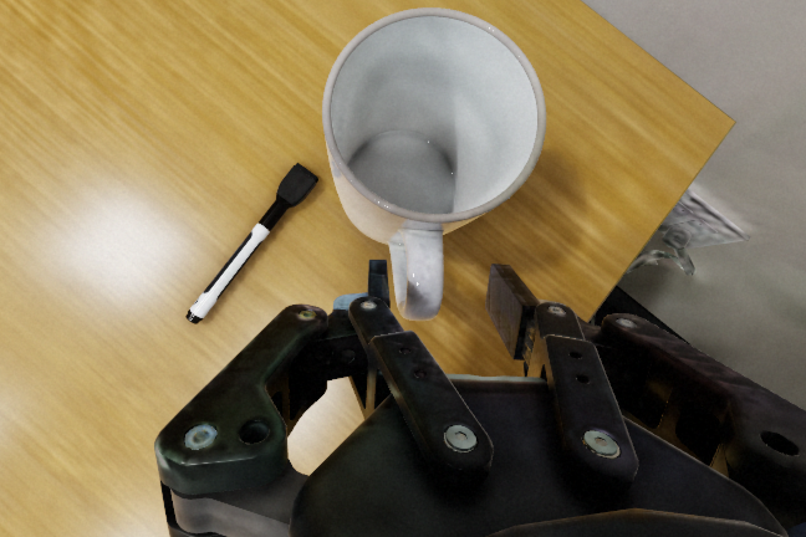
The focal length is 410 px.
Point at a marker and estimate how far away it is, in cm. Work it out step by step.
Location: (200, 306)
Edges: (190, 321), (263, 226)
Apparent span = √((263 - 190)² + (321 - 226)²) = 120 px
Physical span ≈ 7.4 cm
Distance from the camera = focal length · physical span / apparent span = 410 · 7.4 / 120 = 25.3 cm
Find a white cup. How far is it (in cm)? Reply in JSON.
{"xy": [408, 90], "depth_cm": 22.7}
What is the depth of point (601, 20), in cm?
30.3
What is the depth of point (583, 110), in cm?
29.4
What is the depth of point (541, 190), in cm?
28.5
